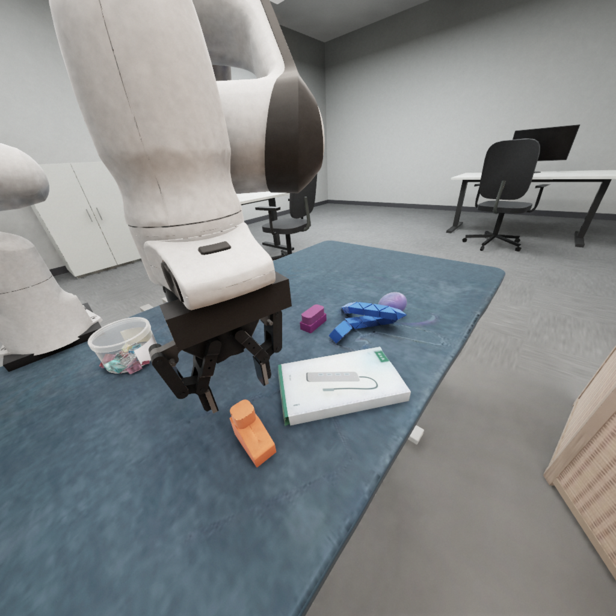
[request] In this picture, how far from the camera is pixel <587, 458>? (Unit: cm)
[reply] 78.5
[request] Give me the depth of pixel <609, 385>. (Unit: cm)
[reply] 79.7
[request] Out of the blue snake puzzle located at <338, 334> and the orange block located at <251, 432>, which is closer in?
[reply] orange block
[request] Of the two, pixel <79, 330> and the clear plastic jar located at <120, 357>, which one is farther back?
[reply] pixel <79, 330>
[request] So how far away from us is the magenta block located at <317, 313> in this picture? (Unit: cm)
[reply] 57.6
